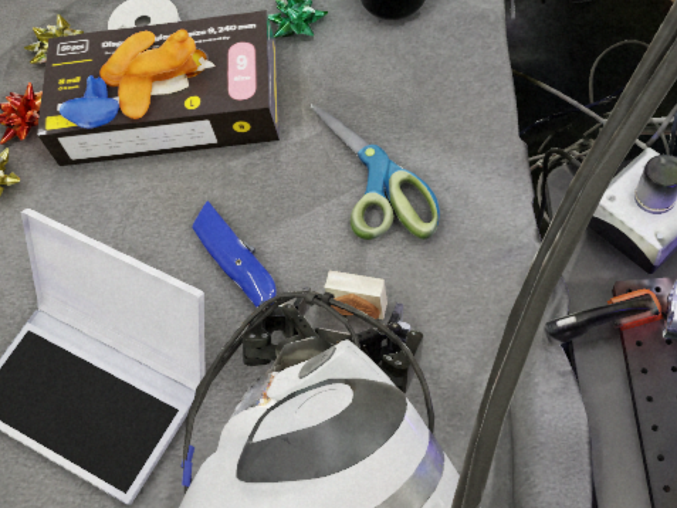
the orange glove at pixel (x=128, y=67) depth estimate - 90.7 centimeters
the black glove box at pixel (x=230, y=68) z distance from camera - 90.4 centimeters
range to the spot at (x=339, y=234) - 86.5 centimeters
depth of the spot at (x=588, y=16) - 187.9 centimeters
